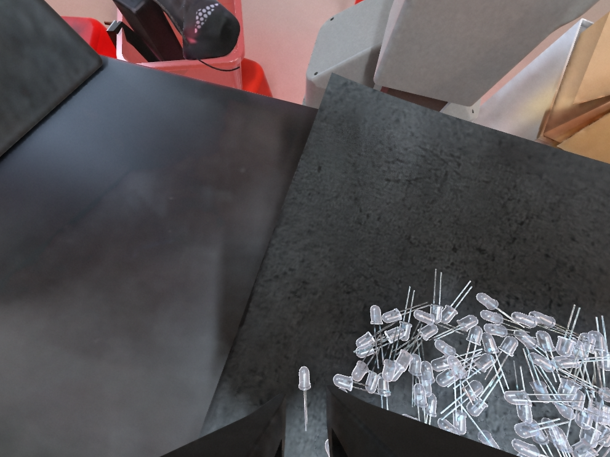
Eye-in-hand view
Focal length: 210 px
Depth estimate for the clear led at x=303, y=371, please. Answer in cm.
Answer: Looks like 9.6 cm.
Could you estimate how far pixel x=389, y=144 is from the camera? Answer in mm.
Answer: About 119 mm.
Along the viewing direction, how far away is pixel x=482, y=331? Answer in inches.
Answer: Roughly 4.2 in from the viewpoint.
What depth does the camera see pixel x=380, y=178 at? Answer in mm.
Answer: The camera is 118 mm from pixel x=380, y=178.
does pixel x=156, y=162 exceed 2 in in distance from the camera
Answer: Yes
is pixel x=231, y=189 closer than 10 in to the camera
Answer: Yes
